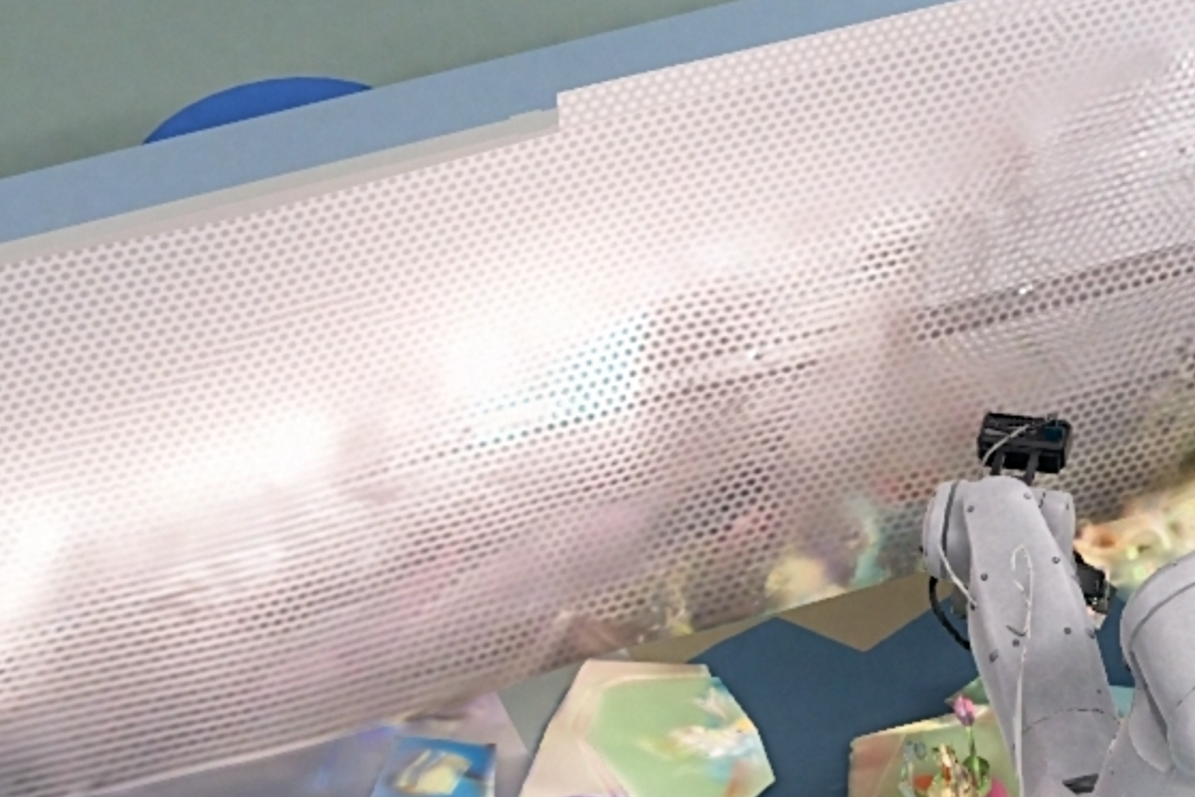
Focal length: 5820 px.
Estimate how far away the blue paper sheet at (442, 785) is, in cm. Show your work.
Real size ~ 9.2 cm
Opposite edges: (377, 780), (494, 790)
Size in the image = sqrt((494 - 377)**2 + (790 - 780)**2) = 117 px
Depth = focal length * real size / size in the image = 5820 * 9.2 / 117 = 457.6 cm
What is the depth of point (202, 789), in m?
4.490
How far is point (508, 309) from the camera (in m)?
4.326
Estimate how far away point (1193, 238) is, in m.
4.494
